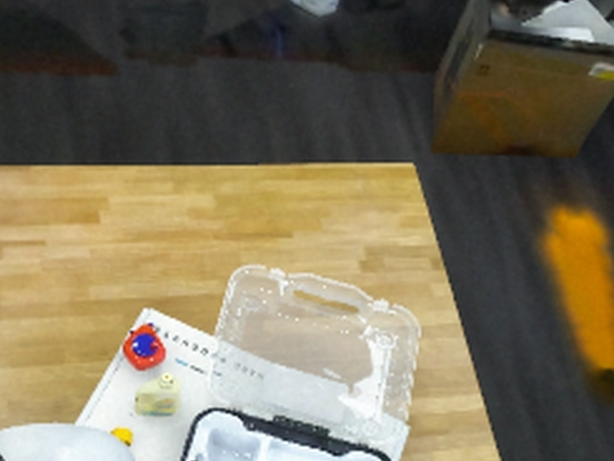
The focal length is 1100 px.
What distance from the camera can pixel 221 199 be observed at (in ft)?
6.177

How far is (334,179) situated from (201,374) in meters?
0.545

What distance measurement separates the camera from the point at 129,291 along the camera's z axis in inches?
68.35

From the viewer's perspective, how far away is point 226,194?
189.1 centimetres

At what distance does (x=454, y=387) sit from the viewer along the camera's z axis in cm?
176.6

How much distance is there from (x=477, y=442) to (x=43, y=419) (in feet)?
2.160

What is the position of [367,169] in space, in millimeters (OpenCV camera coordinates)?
(109, -110, 1996)

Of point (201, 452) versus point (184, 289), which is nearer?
point (201, 452)

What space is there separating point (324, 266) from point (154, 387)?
1.597 ft

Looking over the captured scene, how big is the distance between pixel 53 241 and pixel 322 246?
43.7cm

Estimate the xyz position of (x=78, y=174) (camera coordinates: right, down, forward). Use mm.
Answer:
(-374, -92, 1847)

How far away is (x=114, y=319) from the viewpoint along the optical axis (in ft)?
5.583

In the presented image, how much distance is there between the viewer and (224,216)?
6.110ft

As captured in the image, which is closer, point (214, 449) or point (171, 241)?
point (214, 449)

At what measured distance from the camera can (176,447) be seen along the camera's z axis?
1481 millimetres

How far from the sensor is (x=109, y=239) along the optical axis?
1.785 meters
